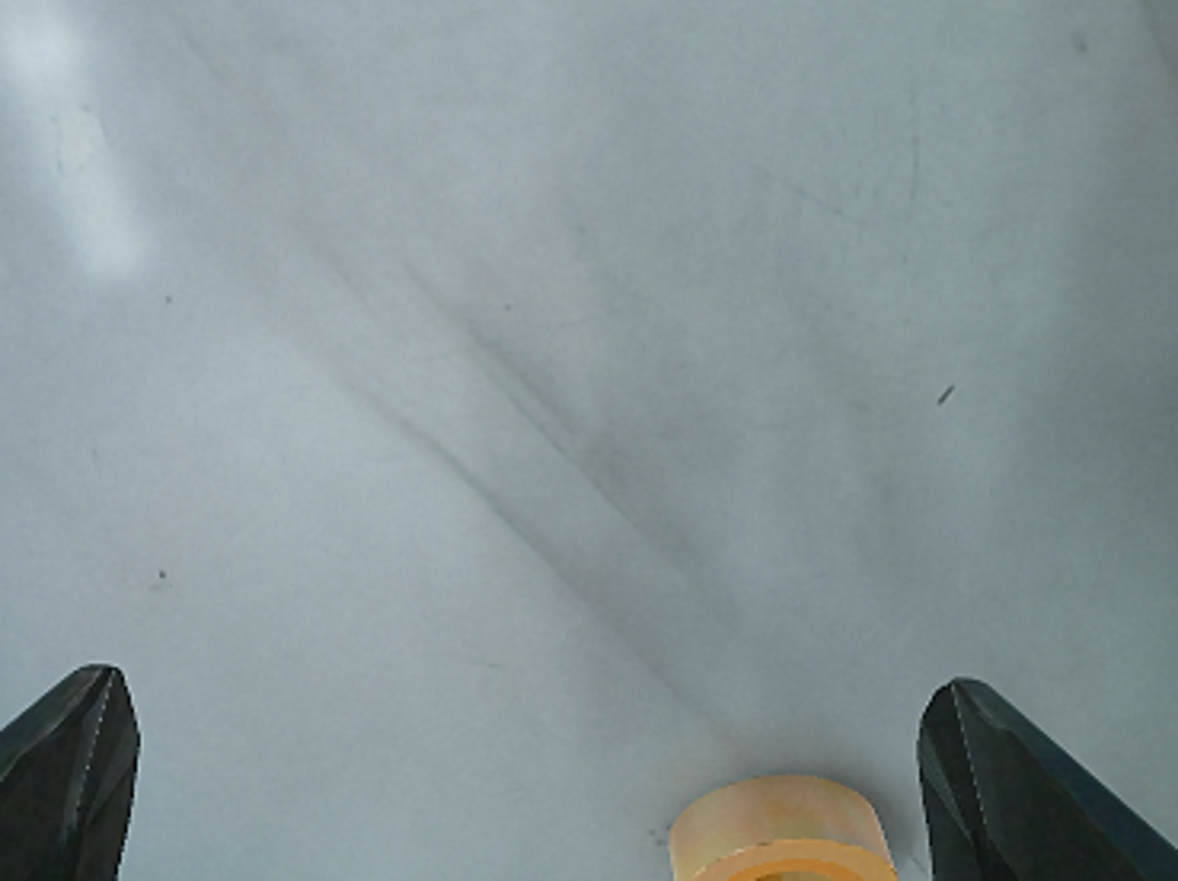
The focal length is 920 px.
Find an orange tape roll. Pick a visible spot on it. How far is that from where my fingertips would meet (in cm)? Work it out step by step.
Where the fingertips would meet: at (522, 722), depth: about 9.9 cm
Orange tape roll: at (796, 841), depth: about 20.2 cm
Forward = object depth - fingertip depth = 20.2 - 9.9 = 10.3 cm
Right of the fingertips: about 6.3 cm
Down from the fingertips: about 6.8 cm
Total distance = sqrt(forward^2 + right^2 + down^2) = sqrt(10.3^2 + 6.3^2 + 6.8^2) = 13.9 cm
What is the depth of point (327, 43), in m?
0.13
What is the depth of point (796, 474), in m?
0.17
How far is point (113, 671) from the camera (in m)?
0.10
